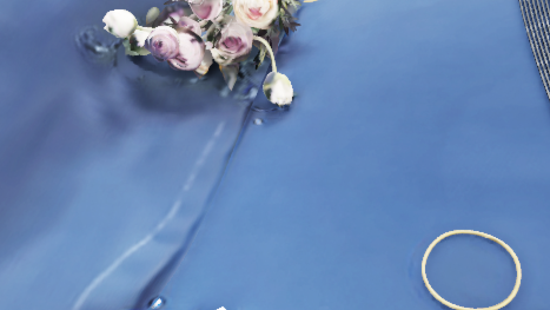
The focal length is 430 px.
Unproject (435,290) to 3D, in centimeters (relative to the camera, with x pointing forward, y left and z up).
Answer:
(20.3, -7.5, -6.4)

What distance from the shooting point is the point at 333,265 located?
23.1cm

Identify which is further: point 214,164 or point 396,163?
point 214,164

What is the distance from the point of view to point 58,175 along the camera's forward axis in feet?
1.052

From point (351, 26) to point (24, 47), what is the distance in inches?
10.67

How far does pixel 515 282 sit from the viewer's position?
0.193 m

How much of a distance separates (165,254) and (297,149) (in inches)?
4.47

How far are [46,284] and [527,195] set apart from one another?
28.2 centimetres

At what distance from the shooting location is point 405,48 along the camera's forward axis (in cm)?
33.9

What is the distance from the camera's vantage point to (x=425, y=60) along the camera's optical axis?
1.051ft

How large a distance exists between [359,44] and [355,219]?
7.01 inches

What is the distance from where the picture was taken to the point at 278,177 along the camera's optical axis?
29.2 centimetres

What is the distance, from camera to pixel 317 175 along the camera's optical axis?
281 millimetres

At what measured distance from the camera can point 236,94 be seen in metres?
0.380

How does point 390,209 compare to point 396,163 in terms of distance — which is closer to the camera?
point 390,209

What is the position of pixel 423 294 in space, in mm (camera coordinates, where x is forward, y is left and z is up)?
(204, -70, -66)

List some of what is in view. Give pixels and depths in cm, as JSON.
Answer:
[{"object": "artificial flower bouquet", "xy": [185, 22], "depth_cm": 38.8}]

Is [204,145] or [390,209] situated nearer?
[390,209]
